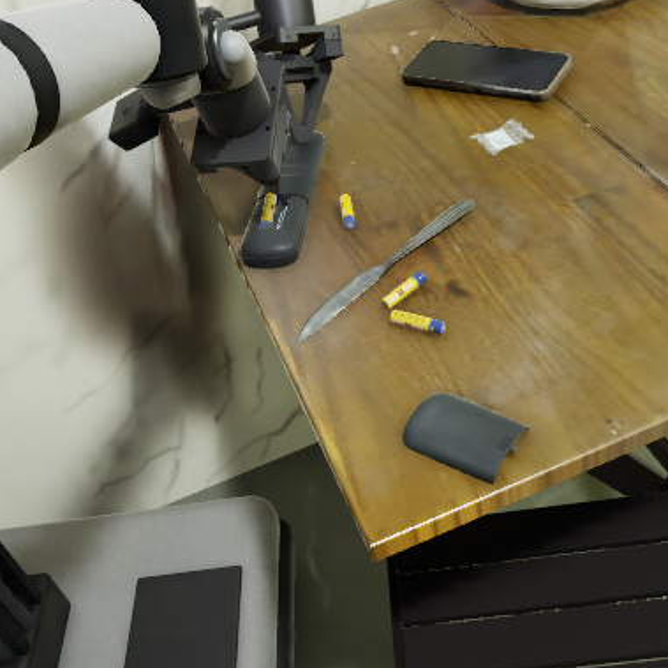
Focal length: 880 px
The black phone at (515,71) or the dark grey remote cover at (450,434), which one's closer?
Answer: dark grey remote cover
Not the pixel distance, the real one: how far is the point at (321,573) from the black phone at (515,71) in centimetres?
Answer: 85.6
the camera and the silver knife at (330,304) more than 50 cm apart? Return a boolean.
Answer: true
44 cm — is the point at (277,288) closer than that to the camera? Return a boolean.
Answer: false
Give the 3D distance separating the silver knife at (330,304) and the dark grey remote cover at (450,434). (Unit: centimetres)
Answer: 17.9
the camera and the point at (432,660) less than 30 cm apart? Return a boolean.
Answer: false
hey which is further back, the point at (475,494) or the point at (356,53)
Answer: point at (356,53)
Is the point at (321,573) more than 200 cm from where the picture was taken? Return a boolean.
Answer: false
